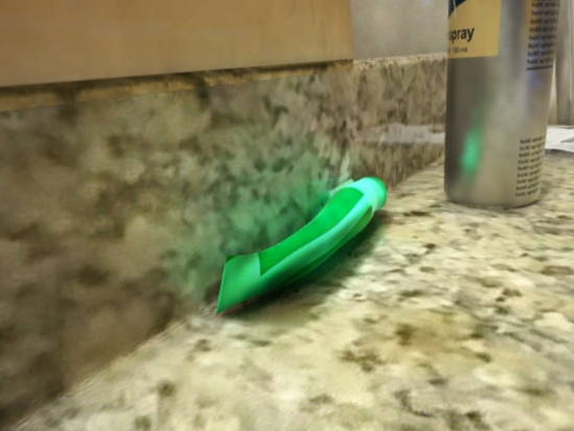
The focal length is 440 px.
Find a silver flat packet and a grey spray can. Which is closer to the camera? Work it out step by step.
Silver flat packet: pixel (562, 141), depth ≈ 34.3 cm
Grey spray can: pixel (510, 130), depth ≈ 21.8 cm
Depths: 21.8 < 34.3
Closer to the camera: grey spray can
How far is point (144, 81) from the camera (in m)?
0.127
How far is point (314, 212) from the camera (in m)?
0.213
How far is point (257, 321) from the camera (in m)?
0.150
